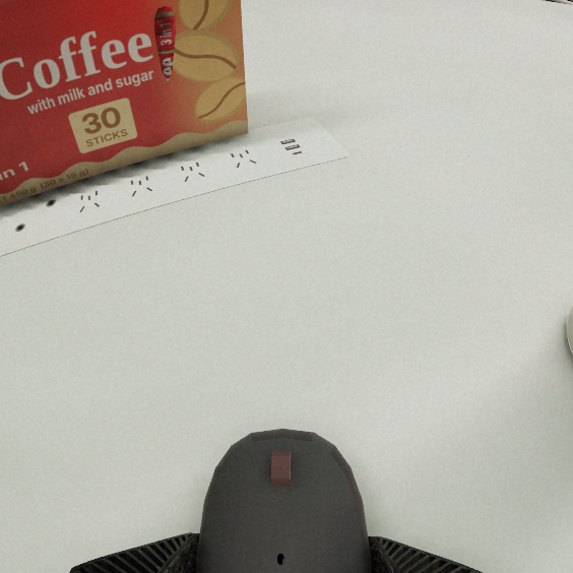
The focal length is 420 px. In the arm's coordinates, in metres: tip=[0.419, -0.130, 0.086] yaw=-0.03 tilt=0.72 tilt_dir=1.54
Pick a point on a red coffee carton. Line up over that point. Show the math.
Red coffee carton: at (56, 96)
Where the gripper would land: (286, 539)
Offset right in the picture ≈ -0.171 m
Offset up in the picture ≈ 0.238 m
Picture right, in the arm's axes = (cos(yaw), sin(yaw)) = (cos(-0.03), sin(-0.03)) = (1.000, -0.030)
Picture up, in the arm's axes = (-sin(yaw), cos(yaw)) = (0.030, 1.000)
Move = offset right × picture right + offset up × picture up = -0.171 × (1.000, -0.030) + 0.238 × (0.030, 1.000) = (-0.164, 0.243) m
New position = tip + move = (0.419, -0.130) + (-0.164, 0.243) = (0.255, 0.113) m
Length of the move = √((-0.164)² + 0.243²) = 0.293 m
Already lined up (within 0.02 m)? 0.293 ≥ 0.02, so no
